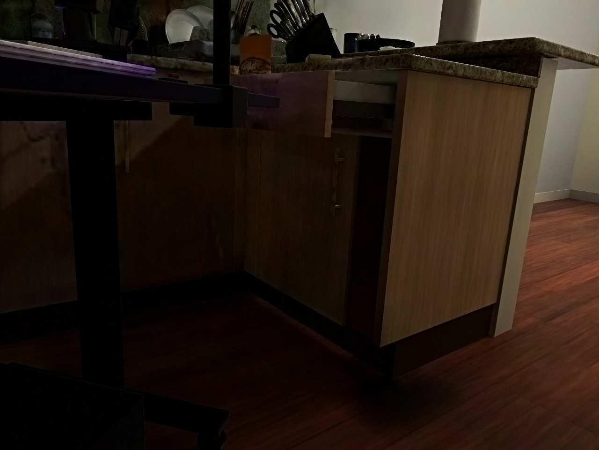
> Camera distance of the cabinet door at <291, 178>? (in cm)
approximately 154 cm
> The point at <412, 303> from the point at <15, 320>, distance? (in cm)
approximately 124 cm
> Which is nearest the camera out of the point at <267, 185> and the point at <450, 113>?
the point at <450, 113>
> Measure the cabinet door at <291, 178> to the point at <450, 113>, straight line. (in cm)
approximately 54 cm
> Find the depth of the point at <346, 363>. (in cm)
approximately 146 cm
